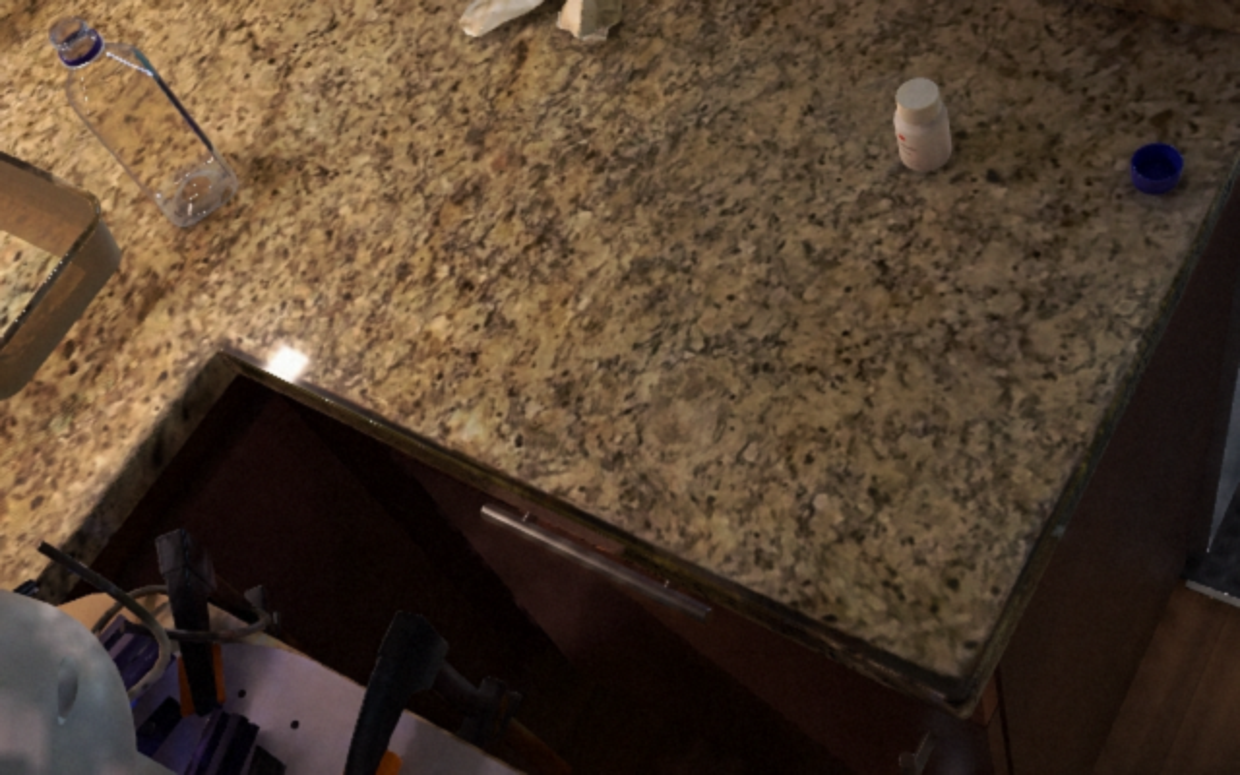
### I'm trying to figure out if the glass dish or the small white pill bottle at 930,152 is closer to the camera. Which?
the small white pill bottle

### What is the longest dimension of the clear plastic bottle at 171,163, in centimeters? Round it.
17 centimetres

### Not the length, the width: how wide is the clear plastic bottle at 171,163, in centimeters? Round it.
6 centimetres

